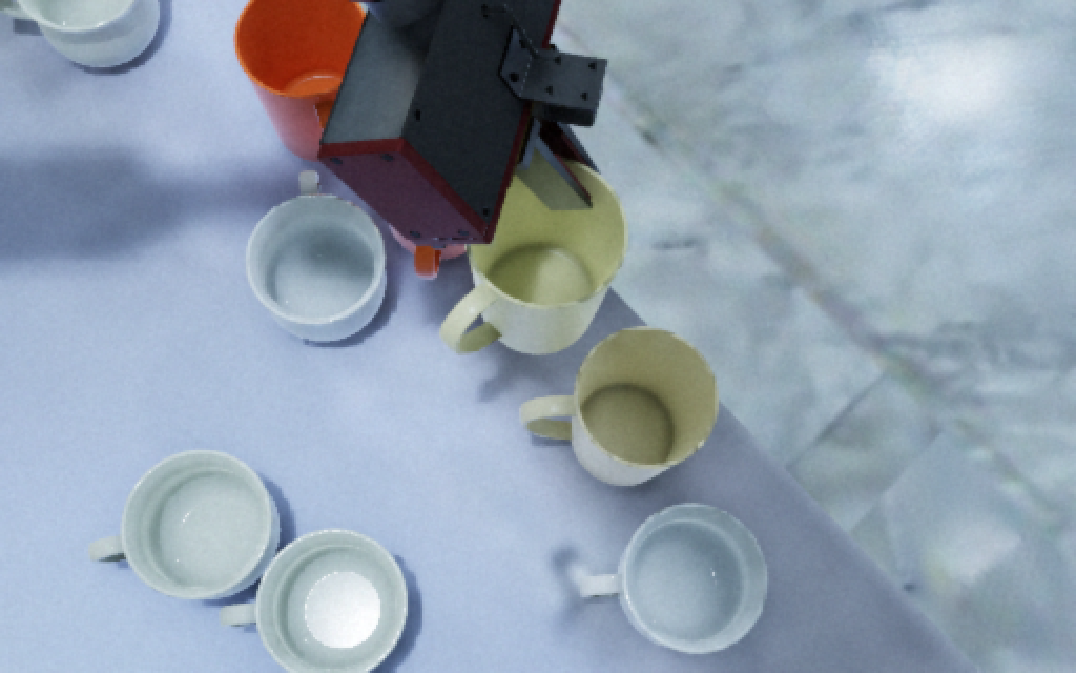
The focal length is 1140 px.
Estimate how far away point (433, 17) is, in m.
0.458
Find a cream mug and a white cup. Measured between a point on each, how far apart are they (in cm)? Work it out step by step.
Cream mug: at (642, 400), depth ≈ 74.2 cm
White cup: at (349, 617), depth ≈ 69.2 cm
Offset in the image plane ≈ 22.3 cm
Depth offset = 74.2 - 69.2 = 5.0 cm
Distance = sqrt(offset in the image plane^2 + depth offset^2) = sqrt(22.3^2 + 5.0^2) = 22.9 cm
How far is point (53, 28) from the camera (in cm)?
72.6
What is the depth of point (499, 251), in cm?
65.7
